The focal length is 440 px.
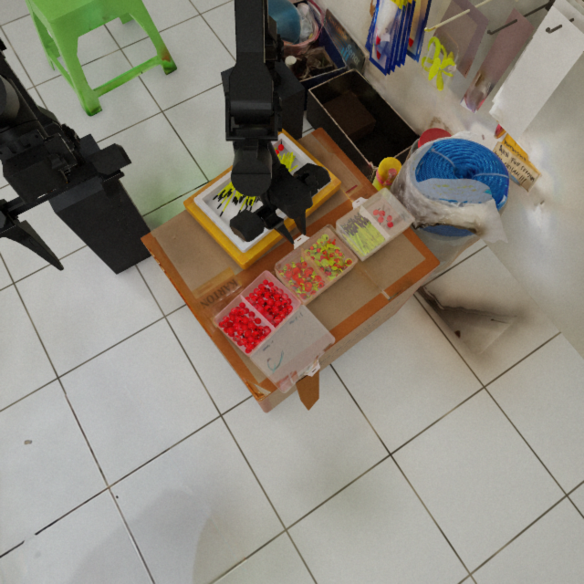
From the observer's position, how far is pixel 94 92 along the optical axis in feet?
4.34

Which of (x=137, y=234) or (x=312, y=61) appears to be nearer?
(x=137, y=234)

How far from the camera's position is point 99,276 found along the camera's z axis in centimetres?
120.0

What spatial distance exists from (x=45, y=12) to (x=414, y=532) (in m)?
1.58

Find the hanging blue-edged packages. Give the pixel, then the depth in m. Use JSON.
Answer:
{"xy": [402, 34], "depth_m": 0.825}

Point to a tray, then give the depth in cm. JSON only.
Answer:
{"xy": [219, 232], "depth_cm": 83.8}

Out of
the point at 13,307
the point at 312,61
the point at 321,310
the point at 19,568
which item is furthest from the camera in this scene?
the point at 312,61

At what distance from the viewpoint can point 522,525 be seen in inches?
40.29

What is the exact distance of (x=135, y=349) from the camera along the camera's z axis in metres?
1.14

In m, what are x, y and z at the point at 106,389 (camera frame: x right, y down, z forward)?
(-0.470, 0.246, 1.104)

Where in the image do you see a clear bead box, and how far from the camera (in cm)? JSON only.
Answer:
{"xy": [285, 366], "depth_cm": 77.2}

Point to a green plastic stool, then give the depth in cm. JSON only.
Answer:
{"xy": [69, 12], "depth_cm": 113.2}

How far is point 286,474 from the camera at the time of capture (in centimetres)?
104.9

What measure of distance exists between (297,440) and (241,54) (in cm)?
84.2

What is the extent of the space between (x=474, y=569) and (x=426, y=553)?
110 millimetres

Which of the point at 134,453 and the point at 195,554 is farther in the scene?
the point at 134,453

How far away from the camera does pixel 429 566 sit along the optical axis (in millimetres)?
992

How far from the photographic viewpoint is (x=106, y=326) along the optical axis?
115.6 cm

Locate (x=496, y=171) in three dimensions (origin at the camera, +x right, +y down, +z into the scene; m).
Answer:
(0.430, -0.254, 0.915)

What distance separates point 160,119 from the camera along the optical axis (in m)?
1.37

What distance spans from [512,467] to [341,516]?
0.43 m
